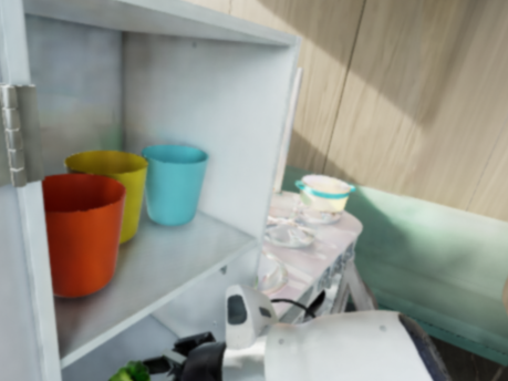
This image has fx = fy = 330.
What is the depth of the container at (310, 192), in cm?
81.5
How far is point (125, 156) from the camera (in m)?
0.36
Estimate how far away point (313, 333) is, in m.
0.28
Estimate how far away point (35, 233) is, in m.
0.17
